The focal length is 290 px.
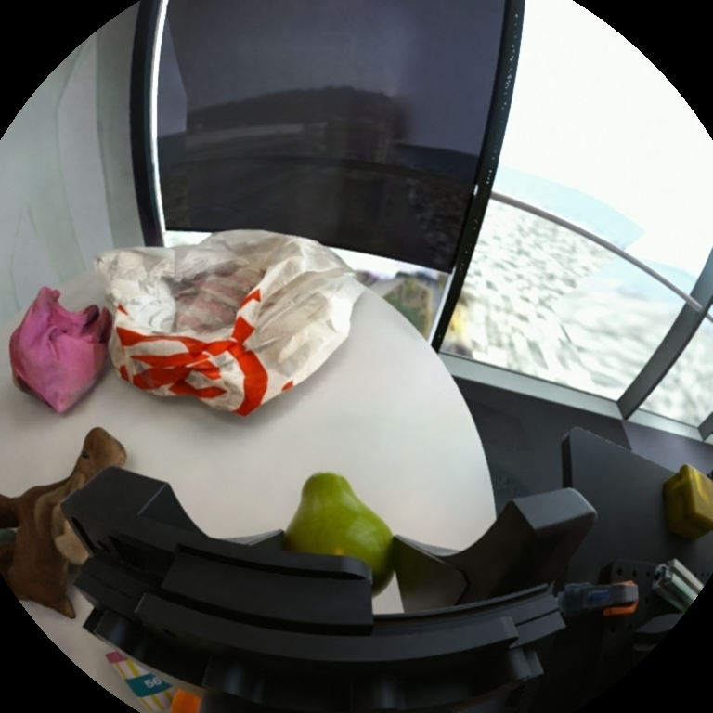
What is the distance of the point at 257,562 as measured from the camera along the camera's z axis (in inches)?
1.23

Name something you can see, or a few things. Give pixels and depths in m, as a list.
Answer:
- pink bag (57,350): 0.191 m

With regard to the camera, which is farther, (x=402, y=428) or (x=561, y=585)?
(x=402, y=428)

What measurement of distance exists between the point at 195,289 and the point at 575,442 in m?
0.558

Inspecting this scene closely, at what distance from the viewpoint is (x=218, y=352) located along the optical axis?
26.5cm

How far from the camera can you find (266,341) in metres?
0.294

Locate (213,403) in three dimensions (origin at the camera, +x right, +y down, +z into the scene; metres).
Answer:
(-0.136, 0.044, 0.247)

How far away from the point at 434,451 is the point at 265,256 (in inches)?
16.91

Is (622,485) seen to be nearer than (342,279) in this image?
Yes

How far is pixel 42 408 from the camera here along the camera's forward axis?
0.697 ft

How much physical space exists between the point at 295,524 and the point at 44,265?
4.291ft

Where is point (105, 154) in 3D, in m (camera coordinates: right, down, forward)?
(-1.060, -0.852, 0.656)

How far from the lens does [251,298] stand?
0.885ft

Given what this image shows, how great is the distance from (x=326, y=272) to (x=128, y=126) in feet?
4.382

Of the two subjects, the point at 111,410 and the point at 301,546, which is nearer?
the point at 301,546

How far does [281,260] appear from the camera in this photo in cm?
29.3

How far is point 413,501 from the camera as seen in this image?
0.744ft

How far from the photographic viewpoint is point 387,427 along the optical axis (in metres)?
0.285
